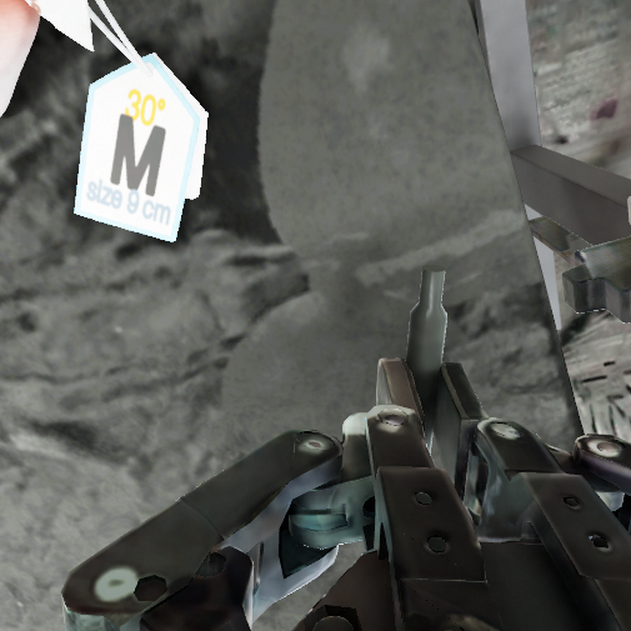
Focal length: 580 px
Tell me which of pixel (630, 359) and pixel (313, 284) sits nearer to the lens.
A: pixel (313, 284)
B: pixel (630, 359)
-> A: pixel (313, 284)
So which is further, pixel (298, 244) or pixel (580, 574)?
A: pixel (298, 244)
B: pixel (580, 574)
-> A: pixel (298, 244)
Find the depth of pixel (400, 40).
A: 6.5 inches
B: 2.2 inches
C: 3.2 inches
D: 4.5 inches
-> A: 6.5 inches
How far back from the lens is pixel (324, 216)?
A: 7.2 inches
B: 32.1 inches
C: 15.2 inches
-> A: 7.2 inches
